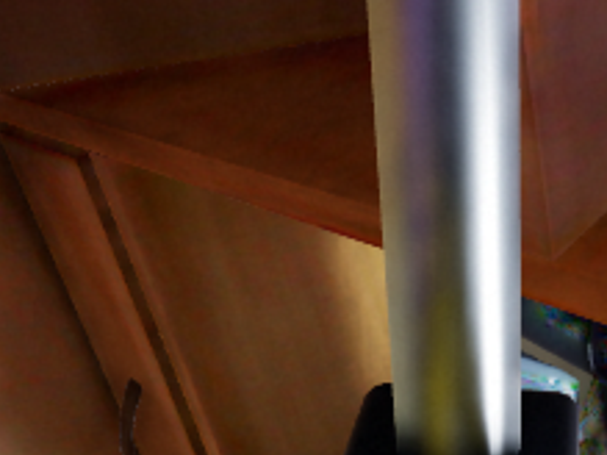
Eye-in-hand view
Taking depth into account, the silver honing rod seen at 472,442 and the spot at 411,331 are 10 millimetres apart.
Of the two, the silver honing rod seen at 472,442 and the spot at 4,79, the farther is the spot at 4,79.
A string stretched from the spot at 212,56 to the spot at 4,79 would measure 77 millimetres.
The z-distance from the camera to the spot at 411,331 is 74 millimetres.
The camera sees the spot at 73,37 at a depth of 382 millimetres.
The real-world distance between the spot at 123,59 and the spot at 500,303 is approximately 327 millimetres.
